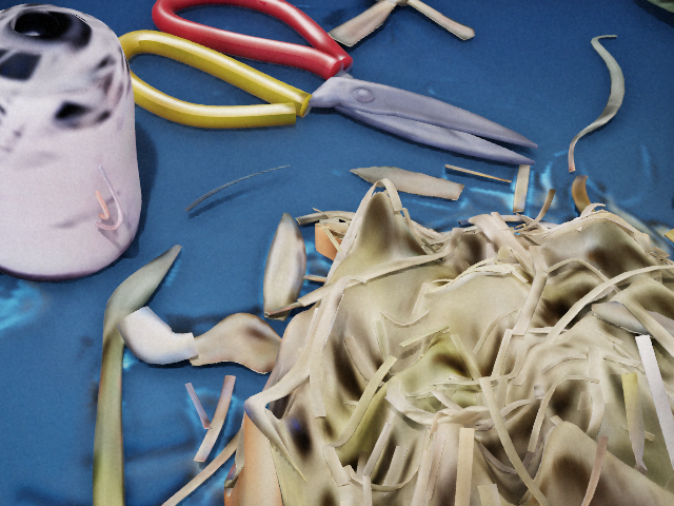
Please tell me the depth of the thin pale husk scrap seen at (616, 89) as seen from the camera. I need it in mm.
~614 mm
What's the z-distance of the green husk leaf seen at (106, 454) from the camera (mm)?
~419 mm
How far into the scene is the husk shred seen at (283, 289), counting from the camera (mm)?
~487 mm
